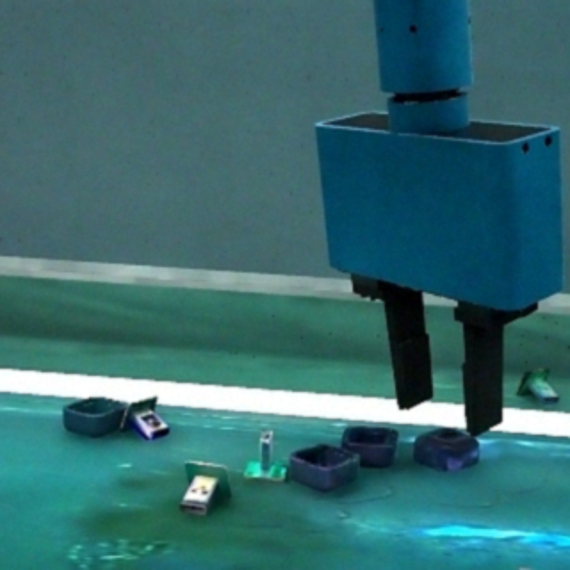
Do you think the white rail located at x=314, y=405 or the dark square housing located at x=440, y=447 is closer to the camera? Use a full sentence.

Of the white rail located at x=314, y=405 and the dark square housing located at x=440, y=447, the one in front from the camera's view is the dark square housing.

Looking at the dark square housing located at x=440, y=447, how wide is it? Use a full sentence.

A gripper closing on the dark square housing located at x=440, y=447 needs an opening of about 0.037 metres.

